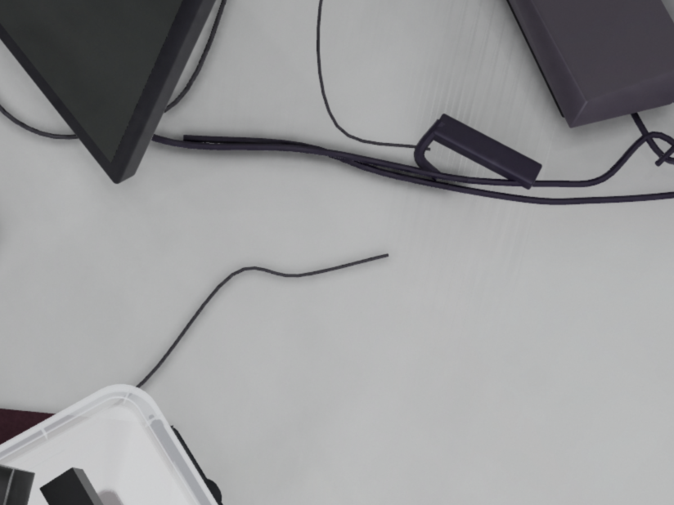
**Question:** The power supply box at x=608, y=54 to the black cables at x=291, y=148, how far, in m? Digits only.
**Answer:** 0.28

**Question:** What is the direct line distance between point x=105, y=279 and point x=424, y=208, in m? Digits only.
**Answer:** 0.27

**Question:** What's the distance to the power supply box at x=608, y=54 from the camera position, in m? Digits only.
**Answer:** 1.51

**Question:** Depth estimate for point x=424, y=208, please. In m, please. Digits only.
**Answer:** 1.49

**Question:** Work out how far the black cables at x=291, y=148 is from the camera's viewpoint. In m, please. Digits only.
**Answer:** 1.48

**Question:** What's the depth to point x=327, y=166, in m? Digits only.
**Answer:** 1.49

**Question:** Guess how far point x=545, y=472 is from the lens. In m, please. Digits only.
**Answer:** 1.42

